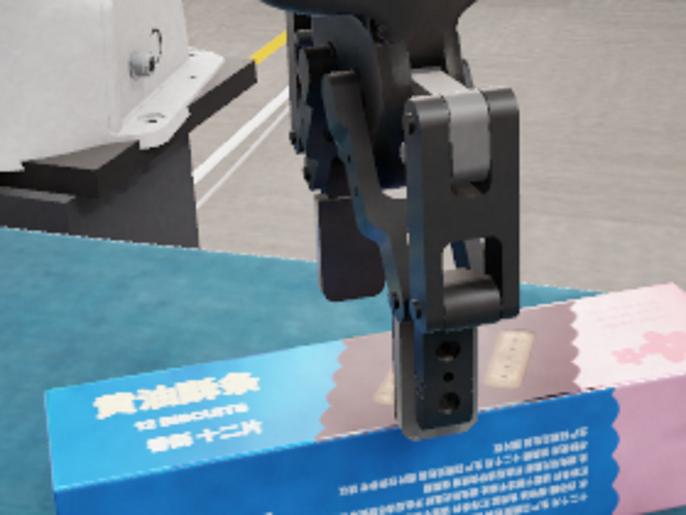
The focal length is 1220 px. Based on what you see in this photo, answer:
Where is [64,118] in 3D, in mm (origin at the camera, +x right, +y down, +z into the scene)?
(-153, -76, 660)

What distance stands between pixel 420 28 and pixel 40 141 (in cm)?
40.2

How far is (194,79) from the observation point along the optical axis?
2.505ft

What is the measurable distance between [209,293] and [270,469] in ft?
0.642

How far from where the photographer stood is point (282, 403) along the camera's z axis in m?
0.375

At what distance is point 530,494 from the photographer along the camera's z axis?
1.258 feet

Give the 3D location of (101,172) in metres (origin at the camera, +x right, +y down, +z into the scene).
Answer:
(-0.129, -0.045, 0.646)

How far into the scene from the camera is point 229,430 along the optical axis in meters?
0.363

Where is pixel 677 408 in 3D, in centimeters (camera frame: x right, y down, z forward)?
(10.2, 4.5, 38.7)

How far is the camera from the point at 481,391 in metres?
0.378

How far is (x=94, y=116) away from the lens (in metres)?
0.667

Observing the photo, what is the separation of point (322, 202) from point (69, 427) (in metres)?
0.107

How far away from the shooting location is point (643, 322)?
41.1 cm

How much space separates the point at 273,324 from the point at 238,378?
0.127m

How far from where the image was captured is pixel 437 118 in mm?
279

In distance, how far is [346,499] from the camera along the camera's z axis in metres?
0.367
